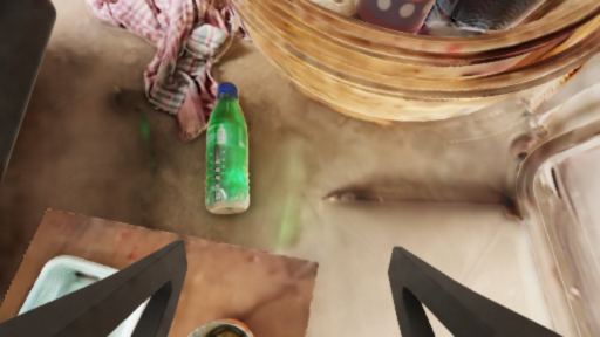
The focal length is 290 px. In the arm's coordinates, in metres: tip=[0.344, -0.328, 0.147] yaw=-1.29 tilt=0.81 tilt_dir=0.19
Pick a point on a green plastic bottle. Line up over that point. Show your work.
Green plastic bottle: pixel (229, 149)
Going straight down, the gripper lands at: (269, 270)
Offset right in the picture ~ -0.057 m
Offset up in the picture ~ 0.139 m
Picture right, in the arm's axes = (cos(yaw), sin(yaw)) = (cos(-1.29), sin(-1.29)) = (0.277, -0.961)
Picture up, in the arm's axes = (-sin(yaw), cos(yaw)) = (0.961, 0.277)
Move = offset right * picture right + offset up * picture up = -0.057 * (0.277, -0.961) + 0.139 * (0.961, 0.277) = (0.118, 0.093) m
Target = tip + move = (0.344, -0.328) + (0.118, 0.093) = (0.462, -0.235) m
Length of the move = sqrt(0.118**2 + 0.093**2) = 0.150 m
Lined up before moving (within 0.02 m)? 0.150 >= 0.02, so no
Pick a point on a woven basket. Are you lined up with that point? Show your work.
Woven basket: pixel (545, 67)
Going straight down, the gripper lands at: (269, 270)
Offset right in the picture ~ 0.281 m
Offset up in the picture ~ 0.212 m
Picture right, in the arm's axes = (cos(yaw), sin(yaw)) = (cos(-1.29), sin(-1.29)) = (0.277, -0.961)
Picture up, in the arm's axes = (-sin(yaw), cos(yaw)) = (0.961, 0.277)
Move = offset right * picture right + offset up * picture up = 0.281 * (0.277, -0.961) + 0.212 * (0.961, 0.277) = (0.282, -0.211) m
Target = tip + move = (0.344, -0.328) + (0.282, -0.211) = (0.626, -0.539) m
Length of the move = sqrt(0.282**2 + (-0.211)**2) = 0.352 m
Lined up (within 0.02 m)? 0.352 >= 0.02, so no
